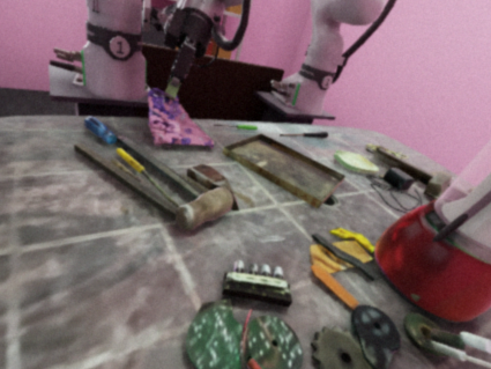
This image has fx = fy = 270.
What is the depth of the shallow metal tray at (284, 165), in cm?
58.9
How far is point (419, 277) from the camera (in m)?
0.33
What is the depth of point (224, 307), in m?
0.28
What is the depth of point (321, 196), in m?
0.52
